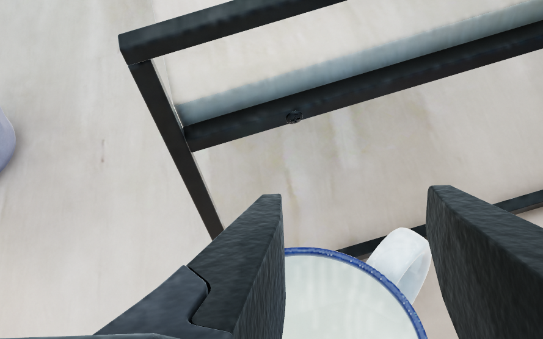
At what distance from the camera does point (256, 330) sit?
0.242 ft

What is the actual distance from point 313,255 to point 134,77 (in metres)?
0.090

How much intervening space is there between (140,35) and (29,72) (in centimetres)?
32.2

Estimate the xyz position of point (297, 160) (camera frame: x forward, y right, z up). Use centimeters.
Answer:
(36.6, 1.6, 0.5)

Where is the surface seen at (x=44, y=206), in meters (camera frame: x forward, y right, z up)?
(0.373, -0.148, -0.024)

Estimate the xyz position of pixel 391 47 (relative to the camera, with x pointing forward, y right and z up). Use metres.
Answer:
(0.207, 0.042, 0.043)

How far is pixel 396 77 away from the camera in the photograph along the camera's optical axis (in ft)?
0.686

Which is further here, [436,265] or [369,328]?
[369,328]

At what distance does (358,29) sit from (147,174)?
208 millimetres

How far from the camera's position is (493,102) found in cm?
37.0

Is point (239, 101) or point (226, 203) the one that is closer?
point (239, 101)

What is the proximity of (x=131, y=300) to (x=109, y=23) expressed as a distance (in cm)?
24.7

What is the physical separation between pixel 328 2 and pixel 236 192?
0.651 feet

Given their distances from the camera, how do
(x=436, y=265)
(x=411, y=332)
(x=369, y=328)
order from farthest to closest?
(x=369, y=328) → (x=411, y=332) → (x=436, y=265)

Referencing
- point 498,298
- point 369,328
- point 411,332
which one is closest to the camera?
point 498,298

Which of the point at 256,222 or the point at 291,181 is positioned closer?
the point at 256,222

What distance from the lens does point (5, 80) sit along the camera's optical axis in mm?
449

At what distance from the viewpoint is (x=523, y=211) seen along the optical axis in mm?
322

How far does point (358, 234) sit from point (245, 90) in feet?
0.501

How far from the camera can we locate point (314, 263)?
0.709 ft

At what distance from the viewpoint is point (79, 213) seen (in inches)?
14.43

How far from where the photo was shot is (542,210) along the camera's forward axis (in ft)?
1.061

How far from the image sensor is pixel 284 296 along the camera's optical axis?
9.9 cm
